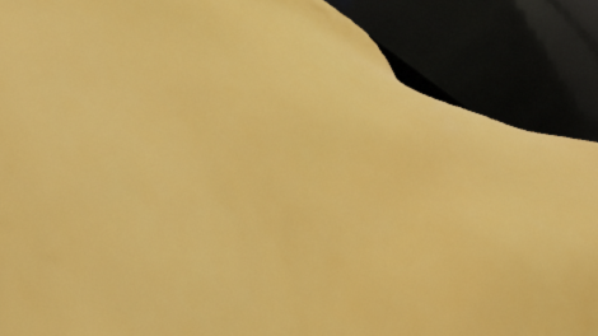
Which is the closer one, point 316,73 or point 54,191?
point 54,191

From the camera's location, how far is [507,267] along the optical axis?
0.099m

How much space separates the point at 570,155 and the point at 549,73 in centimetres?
24.4

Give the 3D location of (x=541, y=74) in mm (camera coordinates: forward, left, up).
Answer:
(351, -123, 48)

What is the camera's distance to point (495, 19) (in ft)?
1.208

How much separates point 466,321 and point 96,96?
0.056 metres

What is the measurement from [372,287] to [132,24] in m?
0.048

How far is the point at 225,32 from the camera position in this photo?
10.6cm

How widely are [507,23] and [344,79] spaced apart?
11.03 inches

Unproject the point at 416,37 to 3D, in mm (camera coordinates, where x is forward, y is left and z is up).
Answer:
(323, -55, 61)

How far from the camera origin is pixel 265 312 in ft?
0.279

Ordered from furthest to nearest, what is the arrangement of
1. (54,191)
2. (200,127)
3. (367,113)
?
(367,113), (200,127), (54,191)

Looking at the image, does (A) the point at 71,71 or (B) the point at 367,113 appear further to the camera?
(B) the point at 367,113

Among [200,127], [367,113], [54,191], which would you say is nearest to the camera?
[54,191]

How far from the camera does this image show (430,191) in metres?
0.108

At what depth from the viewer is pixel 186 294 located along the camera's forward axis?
78 millimetres

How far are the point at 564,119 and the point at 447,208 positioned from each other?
0.252 meters

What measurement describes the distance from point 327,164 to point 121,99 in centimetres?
3.2

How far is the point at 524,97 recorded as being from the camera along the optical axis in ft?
1.083

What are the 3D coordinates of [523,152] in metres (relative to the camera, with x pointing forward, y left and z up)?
(0.125, -0.041, 0.003)

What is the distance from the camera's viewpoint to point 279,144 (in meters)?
0.099

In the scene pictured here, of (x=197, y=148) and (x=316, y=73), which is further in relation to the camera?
(x=316, y=73)

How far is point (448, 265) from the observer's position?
0.320 feet
